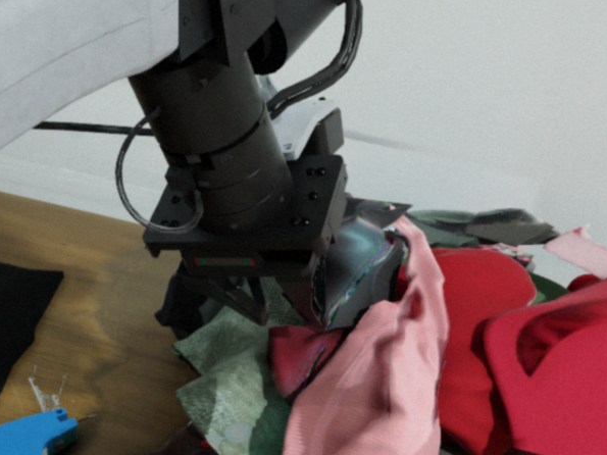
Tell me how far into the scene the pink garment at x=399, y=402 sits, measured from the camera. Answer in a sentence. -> The pink garment at x=399, y=402 lies at roughly 20.3 inches from the camera.
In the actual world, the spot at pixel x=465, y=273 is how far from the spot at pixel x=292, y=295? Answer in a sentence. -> From the spot at pixel x=465, y=273 to the spot at pixel x=292, y=295 it is 8.3 inches.
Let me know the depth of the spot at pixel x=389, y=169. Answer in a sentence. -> The camera sees the spot at pixel x=389, y=169 at a depth of 39.7 inches.
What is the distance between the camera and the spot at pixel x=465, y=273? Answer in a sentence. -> From the viewpoint of this photo, the spot at pixel x=465, y=273 is 26.0 inches away.
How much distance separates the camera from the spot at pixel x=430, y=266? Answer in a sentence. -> The distance between the lens and the spot at pixel x=430, y=266 is 23.7 inches.
